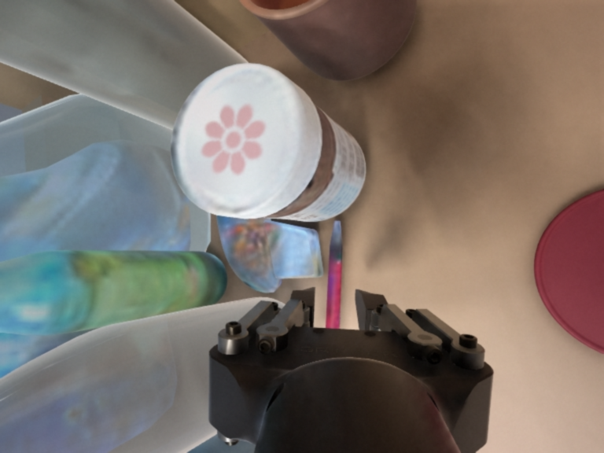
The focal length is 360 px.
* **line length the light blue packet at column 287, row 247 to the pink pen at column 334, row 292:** 48 mm
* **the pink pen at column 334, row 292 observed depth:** 253 mm
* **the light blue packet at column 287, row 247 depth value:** 267 mm
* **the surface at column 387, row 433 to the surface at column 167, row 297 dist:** 215 mm
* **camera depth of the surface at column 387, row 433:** 63 mm
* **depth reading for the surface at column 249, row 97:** 179 mm
